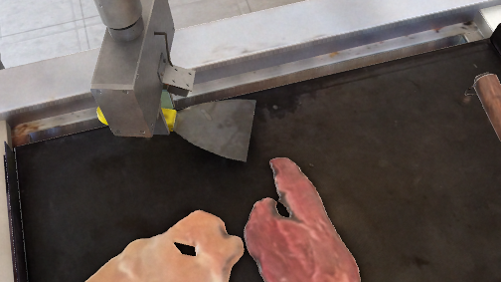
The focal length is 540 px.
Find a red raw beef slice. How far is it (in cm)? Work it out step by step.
Location: (288, 258)
Edges: (258, 268), (333, 226)
Apparent span = sqrt((333 - 258)**2 + (268 - 226)**2) = 86 px
Real span ~ 10.2 cm
Distance from the camera = focal length * real span / apparent span = 540 * 10.2 / 86 = 64.0 cm
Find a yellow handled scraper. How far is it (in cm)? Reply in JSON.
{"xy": [223, 132], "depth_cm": 66.3}
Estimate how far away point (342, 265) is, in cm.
60.0
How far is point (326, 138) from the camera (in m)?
0.684
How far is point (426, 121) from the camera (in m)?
0.685
